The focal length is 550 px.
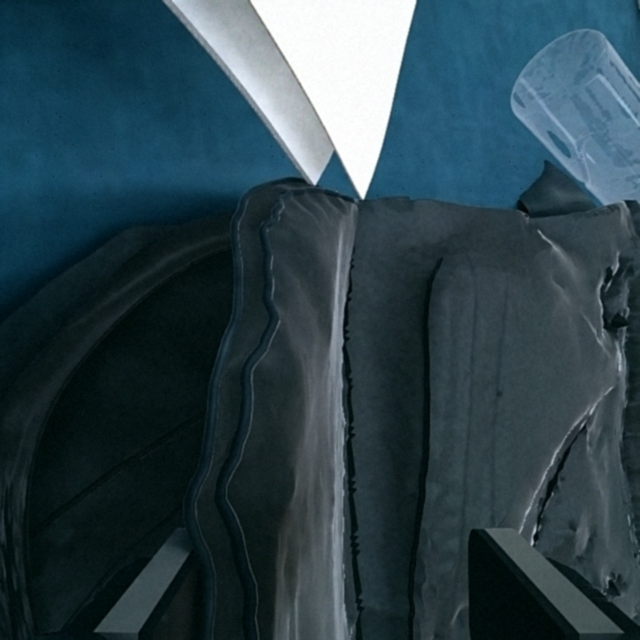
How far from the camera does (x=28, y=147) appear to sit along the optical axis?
0.590ft

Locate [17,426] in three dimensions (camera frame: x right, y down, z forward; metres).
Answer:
(-0.080, 0.028, 0.147)

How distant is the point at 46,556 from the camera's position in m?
0.156

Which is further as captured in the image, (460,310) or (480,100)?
(480,100)

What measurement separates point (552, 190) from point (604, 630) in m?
0.313

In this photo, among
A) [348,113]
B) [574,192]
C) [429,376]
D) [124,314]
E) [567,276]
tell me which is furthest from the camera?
[574,192]

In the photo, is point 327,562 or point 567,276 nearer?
point 327,562

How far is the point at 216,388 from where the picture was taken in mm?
94

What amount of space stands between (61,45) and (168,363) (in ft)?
0.377

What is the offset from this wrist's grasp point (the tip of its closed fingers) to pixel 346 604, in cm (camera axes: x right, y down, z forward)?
(0.5, 5.3, 10.0)

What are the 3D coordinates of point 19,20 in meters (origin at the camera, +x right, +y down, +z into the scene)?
(-0.098, -0.097, 0.179)

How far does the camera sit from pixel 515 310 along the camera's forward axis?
0.224 metres

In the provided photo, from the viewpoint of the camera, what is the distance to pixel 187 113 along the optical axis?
21.1cm

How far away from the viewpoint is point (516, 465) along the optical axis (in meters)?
0.225

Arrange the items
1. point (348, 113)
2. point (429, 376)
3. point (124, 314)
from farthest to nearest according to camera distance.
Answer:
point (429, 376)
point (124, 314)
point (348, 113)

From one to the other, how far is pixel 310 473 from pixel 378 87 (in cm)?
9.5

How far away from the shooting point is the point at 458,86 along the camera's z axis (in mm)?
299

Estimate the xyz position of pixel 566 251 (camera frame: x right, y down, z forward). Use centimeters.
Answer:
(12.0, -3.3, 26.9)

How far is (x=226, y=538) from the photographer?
0.280 feet

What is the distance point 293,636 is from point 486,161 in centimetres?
27.2

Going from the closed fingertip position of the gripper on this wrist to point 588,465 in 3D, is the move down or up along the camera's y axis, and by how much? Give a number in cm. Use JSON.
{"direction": "down", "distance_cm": 2.9}

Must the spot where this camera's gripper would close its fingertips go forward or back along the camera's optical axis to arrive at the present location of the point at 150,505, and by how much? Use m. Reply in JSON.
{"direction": "forward", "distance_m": 0.075}

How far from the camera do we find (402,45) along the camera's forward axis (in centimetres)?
14.3

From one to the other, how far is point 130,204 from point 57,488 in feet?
0.323

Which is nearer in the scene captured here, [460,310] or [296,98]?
[296,98]

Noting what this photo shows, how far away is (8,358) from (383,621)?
159mm

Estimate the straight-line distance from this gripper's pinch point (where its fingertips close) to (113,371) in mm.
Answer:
103
